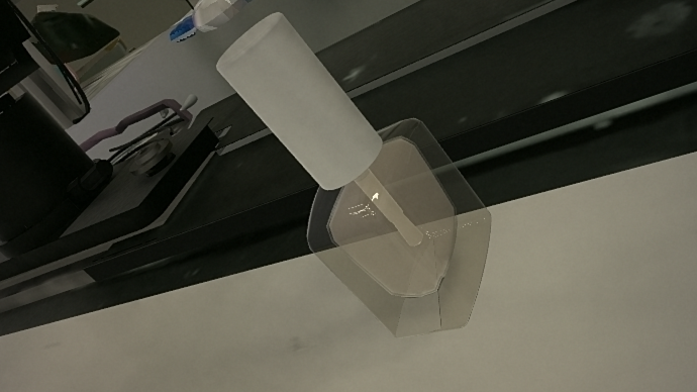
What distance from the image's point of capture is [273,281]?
0.607 ft

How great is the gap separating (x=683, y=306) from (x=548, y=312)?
0.02 m

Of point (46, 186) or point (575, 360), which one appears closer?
point (575, 360)

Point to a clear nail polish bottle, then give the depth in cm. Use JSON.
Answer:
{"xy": [434, 259], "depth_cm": 12.2}

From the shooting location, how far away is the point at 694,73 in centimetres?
15.6

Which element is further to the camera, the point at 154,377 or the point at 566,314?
the point at 154,377

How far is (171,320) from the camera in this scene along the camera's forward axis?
0.664 feet

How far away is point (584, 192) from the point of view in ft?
0.45

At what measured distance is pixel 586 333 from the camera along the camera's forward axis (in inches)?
4.31

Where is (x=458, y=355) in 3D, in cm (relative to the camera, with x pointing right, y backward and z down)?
(2.1, -12.3, 3.1)

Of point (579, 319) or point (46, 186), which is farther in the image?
point (46, 186)

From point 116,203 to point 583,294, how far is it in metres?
0.23

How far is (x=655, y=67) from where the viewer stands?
6.20 inches

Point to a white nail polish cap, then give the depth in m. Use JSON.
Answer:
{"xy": [341, 152], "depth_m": 0.118}

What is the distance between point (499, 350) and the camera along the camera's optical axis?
11.8cm

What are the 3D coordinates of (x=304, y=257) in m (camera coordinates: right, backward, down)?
(-0.013, -0.185, 0.018)

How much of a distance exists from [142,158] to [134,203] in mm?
25

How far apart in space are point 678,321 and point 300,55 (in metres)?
0.08

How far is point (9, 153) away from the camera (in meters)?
0.30
